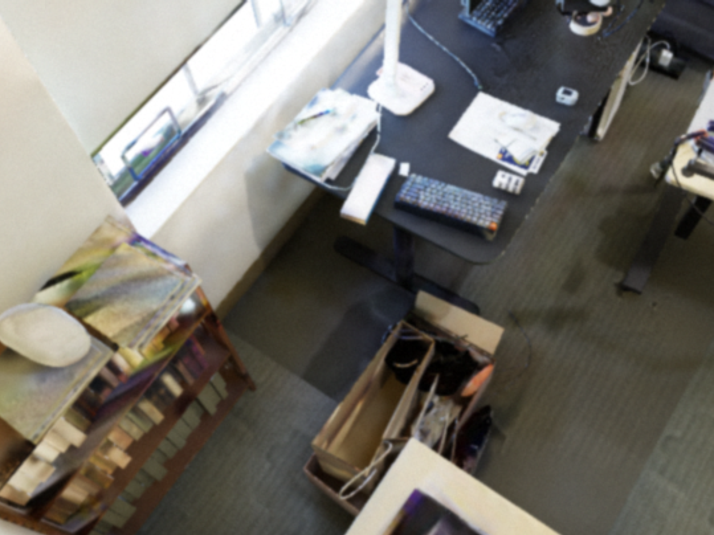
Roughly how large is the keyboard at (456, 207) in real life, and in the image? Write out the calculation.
Actual size ~ 31.0 cm
Edges: (401, 189), (500, 222)
Apparent size = sqrt((500 - 401)**2 + (222 - 189)**2) = 104 px
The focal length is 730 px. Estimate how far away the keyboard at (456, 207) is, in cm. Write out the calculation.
Depth = focal length * actual size / apparent size = 730 * 31.0 / 104 = 217.6 cm
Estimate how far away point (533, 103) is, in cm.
234.9
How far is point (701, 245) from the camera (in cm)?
285.5
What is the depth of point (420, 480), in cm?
181.1
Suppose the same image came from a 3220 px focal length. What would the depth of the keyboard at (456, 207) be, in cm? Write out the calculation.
Depth = focal length * actual size / apparent size = 3220 * 31.0 / 104 = 959.8 cm
